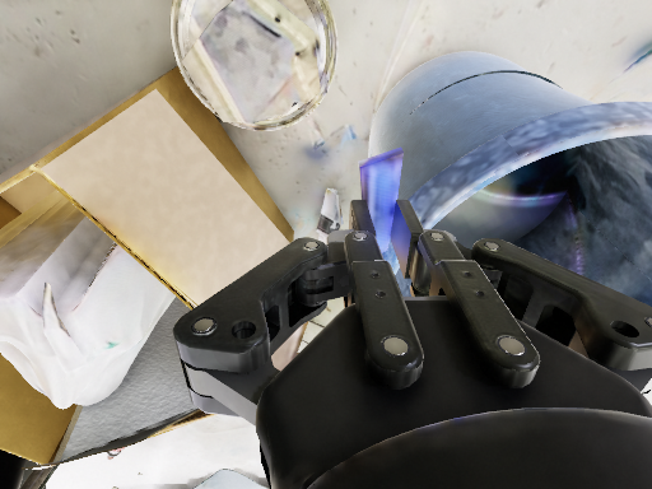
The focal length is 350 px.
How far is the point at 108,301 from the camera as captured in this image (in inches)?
11.17

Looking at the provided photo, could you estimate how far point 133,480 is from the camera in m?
1.184

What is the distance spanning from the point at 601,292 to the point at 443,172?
12.2 centimetres

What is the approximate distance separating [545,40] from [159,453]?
4.395 feet

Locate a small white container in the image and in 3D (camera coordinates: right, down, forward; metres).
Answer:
(327, 214), at (0.003, -0.045, 0.520)

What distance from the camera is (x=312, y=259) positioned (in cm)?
11.5

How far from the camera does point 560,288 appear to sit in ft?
0.335

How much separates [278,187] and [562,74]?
15.61 inches

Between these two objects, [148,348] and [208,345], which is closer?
[208,345]

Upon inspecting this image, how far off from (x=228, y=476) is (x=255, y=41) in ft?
4.268

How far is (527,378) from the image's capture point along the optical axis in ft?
0.235

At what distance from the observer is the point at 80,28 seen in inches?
15.17

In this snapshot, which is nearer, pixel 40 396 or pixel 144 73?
pixel 144 73

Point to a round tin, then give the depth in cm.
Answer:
(285, 124), 37.5 cm

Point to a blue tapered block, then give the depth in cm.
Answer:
(375, 190), 16.1 cm

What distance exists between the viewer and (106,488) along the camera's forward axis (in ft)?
3.994

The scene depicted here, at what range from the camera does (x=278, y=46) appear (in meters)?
0.323

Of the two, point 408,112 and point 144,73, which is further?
point 144,73

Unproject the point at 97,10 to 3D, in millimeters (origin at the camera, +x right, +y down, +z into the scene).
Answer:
(-248, -253, 376)

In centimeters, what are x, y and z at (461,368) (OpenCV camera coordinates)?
(3.0, 2.8, 7.8)
